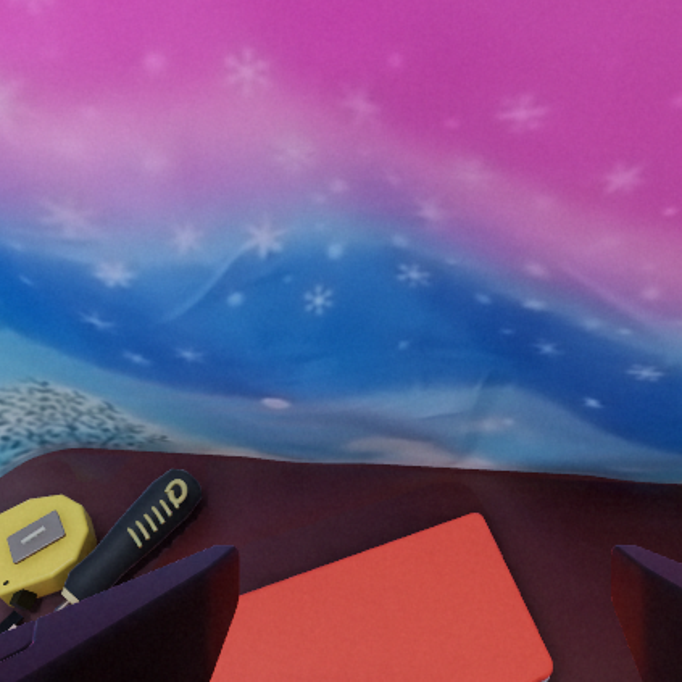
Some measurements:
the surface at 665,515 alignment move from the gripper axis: 18cm right; 12cm down
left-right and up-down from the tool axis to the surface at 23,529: 25cm left; 10cm down
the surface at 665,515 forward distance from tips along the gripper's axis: 31cm
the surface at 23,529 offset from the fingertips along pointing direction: 25cm
